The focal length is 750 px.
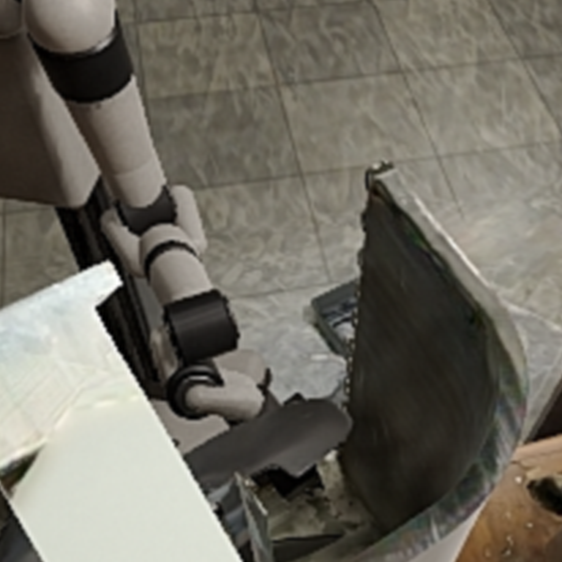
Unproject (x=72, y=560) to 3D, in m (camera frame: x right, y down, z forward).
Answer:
(-0.088, 0.120, 0.318)

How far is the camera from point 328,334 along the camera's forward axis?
6.749 ft

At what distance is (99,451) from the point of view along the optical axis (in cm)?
34.2

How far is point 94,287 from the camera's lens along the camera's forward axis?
0.396 meters

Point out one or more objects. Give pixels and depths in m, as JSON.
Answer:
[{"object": "camouflage cloth", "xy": [549, 497], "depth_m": 0.823}]

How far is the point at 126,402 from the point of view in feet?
1.168

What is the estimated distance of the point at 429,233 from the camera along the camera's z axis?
0.432m

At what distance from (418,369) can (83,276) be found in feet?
0.768

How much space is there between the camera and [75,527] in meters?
0.324

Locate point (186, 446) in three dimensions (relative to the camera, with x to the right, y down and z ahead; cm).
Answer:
(-20.7, 37.2, 166.5)

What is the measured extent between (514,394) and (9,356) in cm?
25.0

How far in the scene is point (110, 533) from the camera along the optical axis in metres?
0.324

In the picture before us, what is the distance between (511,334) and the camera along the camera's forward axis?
0.390m
